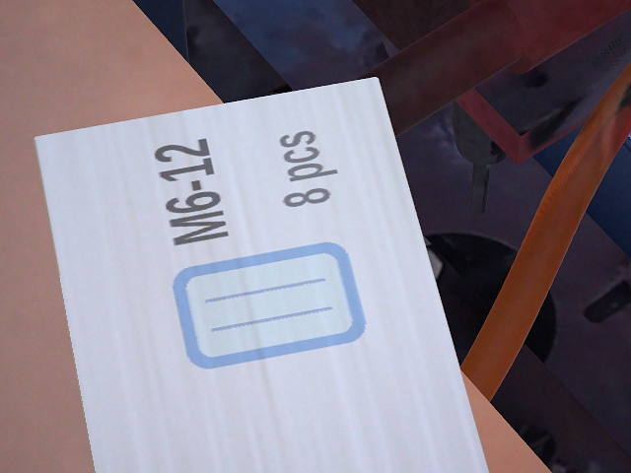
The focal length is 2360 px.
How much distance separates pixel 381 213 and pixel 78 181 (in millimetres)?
74

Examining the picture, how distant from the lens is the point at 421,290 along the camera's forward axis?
555 mm

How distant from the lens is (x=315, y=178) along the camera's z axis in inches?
22.53

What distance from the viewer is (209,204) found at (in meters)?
0.57

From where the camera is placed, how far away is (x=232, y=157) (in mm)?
576

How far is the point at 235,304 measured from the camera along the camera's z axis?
554 millimetres

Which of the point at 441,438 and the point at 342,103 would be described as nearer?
the point at 441,438

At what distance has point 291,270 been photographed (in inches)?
21.98

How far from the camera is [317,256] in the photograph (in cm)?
56.0

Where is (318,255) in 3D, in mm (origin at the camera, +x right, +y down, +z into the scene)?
(1, 5, 561)

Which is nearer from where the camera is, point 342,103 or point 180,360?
point 180,360

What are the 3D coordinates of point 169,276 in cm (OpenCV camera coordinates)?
(-3.5, 0.9, 55.8)

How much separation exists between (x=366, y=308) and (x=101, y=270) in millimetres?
63

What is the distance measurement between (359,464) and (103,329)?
69 mm

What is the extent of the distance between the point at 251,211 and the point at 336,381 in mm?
51

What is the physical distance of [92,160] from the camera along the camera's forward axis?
57.5cm

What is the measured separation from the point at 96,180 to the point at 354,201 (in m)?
0.06

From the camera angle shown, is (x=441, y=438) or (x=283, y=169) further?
(x=283, y=169)

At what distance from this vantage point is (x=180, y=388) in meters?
0.54

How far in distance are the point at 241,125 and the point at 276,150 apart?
1.1cm

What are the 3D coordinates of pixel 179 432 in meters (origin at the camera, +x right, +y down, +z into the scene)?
(-0.031, 0.044, 0.536)
